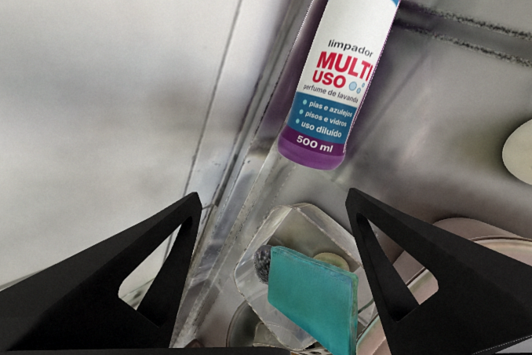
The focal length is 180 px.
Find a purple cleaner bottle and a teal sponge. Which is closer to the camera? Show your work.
Purple cleaner bottle: at (330, 94), depth ≈ 13.7 cm
Teal sponge: at (300, 276), depth ≈ 19.9 cm
Compare the depths: 13.7 < 19.9
Closer: purple cleaner bottle
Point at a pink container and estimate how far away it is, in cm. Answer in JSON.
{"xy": [475, 227], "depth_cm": 12.8}
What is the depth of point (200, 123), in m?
0.171
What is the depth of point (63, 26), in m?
0.081
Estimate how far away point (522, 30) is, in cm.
12.0
